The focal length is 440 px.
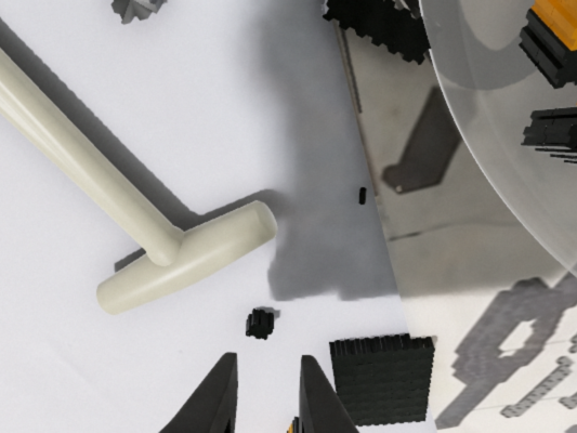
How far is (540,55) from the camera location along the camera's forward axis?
0.222 feet

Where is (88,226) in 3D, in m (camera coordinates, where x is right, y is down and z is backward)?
(-0.050, 0.003, -0.109)

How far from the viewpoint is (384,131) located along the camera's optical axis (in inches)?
3.64

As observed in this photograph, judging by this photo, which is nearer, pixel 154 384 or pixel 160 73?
pixel 160 73

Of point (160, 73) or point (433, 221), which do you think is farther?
point (433, 221)

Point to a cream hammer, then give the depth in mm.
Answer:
[169, 263], 103 mm

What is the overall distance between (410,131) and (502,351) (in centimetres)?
9.4

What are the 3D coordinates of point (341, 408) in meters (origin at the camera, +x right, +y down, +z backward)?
(0.010, 0.036, -0.082)

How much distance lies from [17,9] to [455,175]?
0.305 ft

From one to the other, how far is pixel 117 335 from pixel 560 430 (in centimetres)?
18.1

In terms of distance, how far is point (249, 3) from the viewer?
7.7 cm

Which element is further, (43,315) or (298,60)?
(43,315)

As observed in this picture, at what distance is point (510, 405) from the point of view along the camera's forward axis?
0.17 meters

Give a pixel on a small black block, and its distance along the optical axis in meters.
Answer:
(260, 328), 0.129 meters

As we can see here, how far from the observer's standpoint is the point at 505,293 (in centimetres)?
12.8

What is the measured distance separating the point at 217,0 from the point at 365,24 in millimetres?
26

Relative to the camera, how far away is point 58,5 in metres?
0.08

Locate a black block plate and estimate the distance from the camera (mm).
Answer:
(368, 379), 149 mm

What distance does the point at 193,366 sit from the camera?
15.2 centimetres

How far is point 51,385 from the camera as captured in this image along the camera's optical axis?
15.8cm
